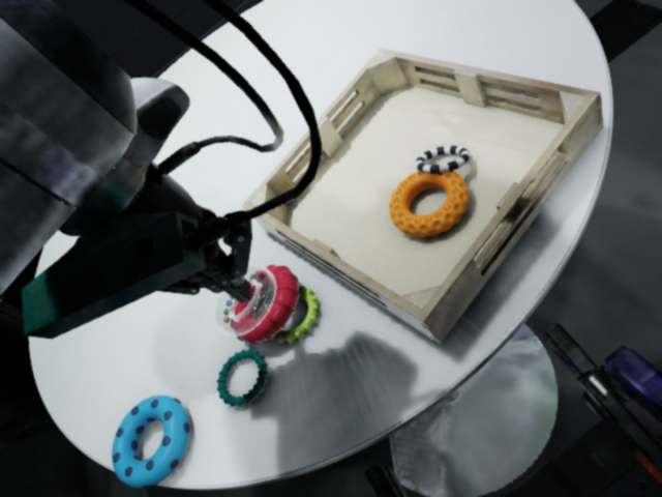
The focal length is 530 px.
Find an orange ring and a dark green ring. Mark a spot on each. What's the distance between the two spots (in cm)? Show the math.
Orange ring: pixel (409, 193), depth ≈ 58.8 cm
Dark green ring: pixel (259, 383), depth ≈ 55.4 cm
Offset in the image plane ≈ 26.1 cm
Depth offset = 58.8 − 55.4 = 3.4 cm
Total distance = √(offset in the image plane² + depth offset²) = √(26.1² + 3.4²) = 26.3 cm
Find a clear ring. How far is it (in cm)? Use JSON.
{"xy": [261, 301], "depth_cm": 54.4}
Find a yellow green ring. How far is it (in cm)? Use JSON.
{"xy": [286, 334], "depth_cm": 57.2}
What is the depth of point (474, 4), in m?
0.748
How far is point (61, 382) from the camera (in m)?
0.714
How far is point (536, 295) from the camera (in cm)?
48.1
